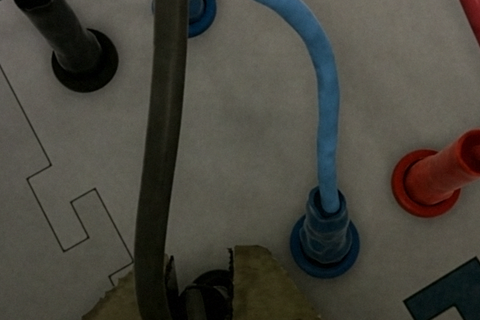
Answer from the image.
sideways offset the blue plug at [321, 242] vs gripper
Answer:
Centering the tool tip on the blue plug at [321, 242] calls for a sideways translation of 1.8cm to the right.
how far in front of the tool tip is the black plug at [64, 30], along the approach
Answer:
Only counting the approach direction, the black plug at [64, 30] is forward of the fingertip plane by 3.7cm.
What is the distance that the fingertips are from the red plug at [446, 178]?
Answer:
Distance from the fingertips to the red plug at [446, 178]: 4.2cm.
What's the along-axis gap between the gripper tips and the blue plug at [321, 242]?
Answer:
Along where the gripper points, the separation between its tips and the blue plug at [321, 242] is 1.2cm.
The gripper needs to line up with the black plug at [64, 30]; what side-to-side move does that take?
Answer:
Seen from the wrist camera, the black plug at [64, 30] is offset from the fingertips by 2.6cm to the left.
